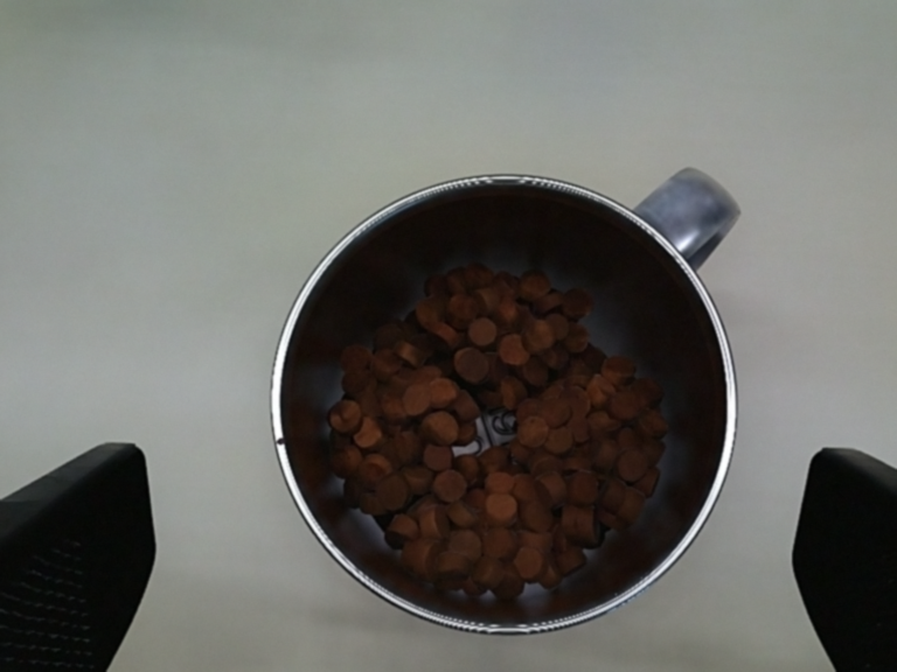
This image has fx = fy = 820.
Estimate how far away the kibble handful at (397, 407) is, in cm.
17.9
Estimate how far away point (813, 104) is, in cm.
24.6
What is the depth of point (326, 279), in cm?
15.4
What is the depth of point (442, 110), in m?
0.247
